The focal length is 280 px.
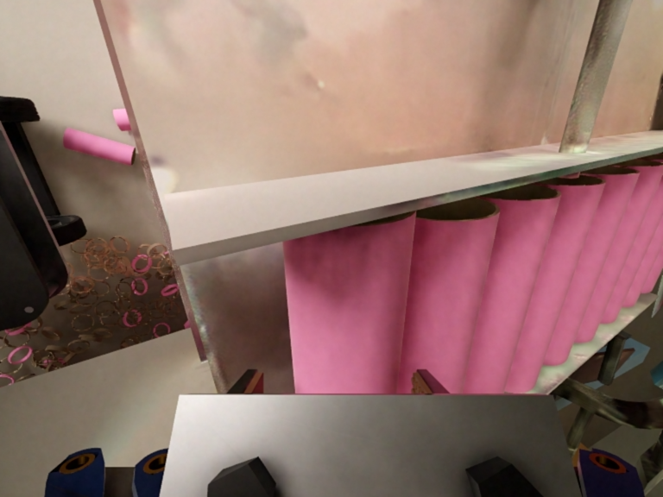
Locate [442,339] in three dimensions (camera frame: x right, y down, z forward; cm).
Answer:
(5.5, 4.5, 14.0)

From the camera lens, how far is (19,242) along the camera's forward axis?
0.489 meters

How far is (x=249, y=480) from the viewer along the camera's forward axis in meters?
0.017

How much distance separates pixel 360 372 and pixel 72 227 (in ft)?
2.934

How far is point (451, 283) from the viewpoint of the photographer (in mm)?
127

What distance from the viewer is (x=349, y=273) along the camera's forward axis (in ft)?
0.310

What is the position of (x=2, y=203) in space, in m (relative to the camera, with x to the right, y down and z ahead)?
(-0.543, -0.075, 0.467)

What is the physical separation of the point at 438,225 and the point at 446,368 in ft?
0.264

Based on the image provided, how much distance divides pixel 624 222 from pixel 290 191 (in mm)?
284

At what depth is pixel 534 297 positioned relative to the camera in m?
0.196

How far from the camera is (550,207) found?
14.3cm

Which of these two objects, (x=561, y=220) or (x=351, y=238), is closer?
(x=351, y=238)

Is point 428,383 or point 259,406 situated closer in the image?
point 259,406

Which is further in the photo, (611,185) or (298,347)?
(611,185)

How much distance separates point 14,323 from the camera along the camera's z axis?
0.529 m

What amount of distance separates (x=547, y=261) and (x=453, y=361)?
0.325 feet

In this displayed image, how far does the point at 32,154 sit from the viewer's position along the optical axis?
0.729m
